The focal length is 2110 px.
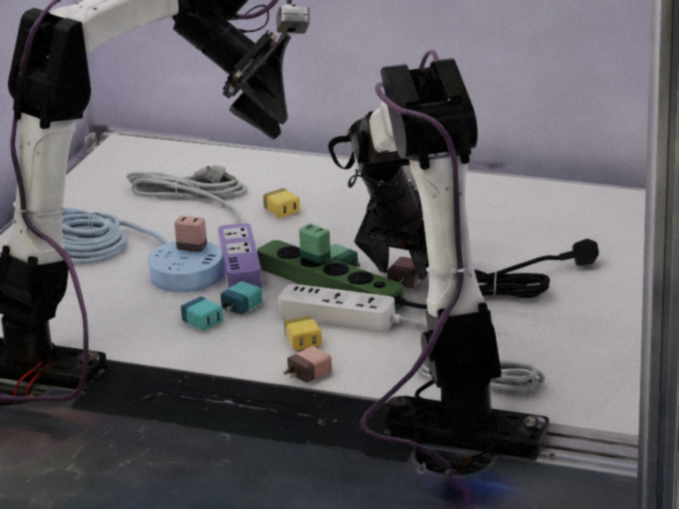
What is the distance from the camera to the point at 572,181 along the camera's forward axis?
3.34 metres

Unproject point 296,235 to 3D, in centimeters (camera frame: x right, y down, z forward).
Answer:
(-6.4, -2.9, 316.9)

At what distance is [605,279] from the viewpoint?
299.8 centimetres

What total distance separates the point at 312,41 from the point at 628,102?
0.52m

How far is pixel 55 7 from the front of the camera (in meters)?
3.45

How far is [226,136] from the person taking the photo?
3.53 metres

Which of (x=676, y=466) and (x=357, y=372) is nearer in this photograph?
(x=676, y=466)

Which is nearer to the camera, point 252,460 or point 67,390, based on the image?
point 252,460

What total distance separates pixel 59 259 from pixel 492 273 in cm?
60.8

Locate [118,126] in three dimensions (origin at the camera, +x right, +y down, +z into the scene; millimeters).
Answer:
(-376, -218, 3594)

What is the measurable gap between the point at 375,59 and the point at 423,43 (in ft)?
0.29

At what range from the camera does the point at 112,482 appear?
2.58 meters

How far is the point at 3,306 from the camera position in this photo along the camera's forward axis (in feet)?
9.23

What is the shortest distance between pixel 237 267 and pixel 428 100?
1.687 feet

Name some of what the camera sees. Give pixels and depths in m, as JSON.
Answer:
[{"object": "blue round power strip", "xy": [168, 274], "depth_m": 3.012}, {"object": "white power strip", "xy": [352, 309], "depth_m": 2.888}]

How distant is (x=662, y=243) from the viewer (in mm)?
2122

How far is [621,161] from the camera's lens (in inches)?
129.92

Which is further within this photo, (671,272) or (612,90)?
(612,90)
